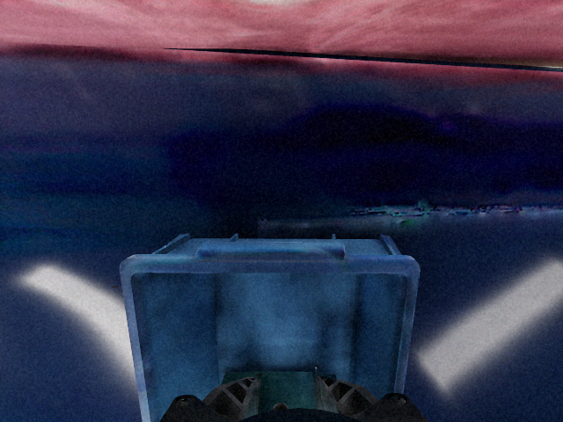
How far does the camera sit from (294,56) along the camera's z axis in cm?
13.2

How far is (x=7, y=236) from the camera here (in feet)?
0.490

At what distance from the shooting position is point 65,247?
0.152m

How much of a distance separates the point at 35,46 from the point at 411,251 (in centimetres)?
18.0

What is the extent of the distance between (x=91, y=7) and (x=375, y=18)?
87 mm

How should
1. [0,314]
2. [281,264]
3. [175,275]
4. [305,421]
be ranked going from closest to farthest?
[305,421]
[281,264]
[175,275]
[0,314]

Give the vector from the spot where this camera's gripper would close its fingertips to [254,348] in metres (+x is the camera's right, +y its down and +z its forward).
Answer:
(-0.016, -0.009, -0.002)

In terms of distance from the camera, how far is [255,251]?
10.3 centimetres

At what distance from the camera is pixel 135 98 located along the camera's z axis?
137 millimetres

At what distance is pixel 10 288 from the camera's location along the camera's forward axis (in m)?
0.158

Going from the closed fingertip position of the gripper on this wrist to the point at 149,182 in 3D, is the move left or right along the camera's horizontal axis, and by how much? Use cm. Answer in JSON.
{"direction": "left", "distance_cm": 6.1}

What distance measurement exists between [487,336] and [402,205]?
8.6 cm

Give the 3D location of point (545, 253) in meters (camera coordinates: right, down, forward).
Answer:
(0.124, 0.020, 0.155)

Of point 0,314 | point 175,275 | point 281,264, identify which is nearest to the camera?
point 281,264

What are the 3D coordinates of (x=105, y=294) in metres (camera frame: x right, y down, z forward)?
(-0.085, 0.041, 0.160)

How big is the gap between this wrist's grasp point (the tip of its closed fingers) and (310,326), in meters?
0.025

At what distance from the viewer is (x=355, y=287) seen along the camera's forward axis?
157mm

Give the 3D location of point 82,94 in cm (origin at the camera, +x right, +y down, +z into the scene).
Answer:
(-8.2, -4.8, 13.6)

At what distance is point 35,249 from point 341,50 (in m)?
0.161

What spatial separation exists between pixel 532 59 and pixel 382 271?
0.119m

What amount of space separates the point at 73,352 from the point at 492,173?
220mm

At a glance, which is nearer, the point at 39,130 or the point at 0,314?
the point at 39,130

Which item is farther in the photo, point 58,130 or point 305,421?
point 58,130

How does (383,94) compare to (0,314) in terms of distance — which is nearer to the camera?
(383,94)

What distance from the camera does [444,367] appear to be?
17.4cm

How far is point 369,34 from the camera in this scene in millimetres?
120
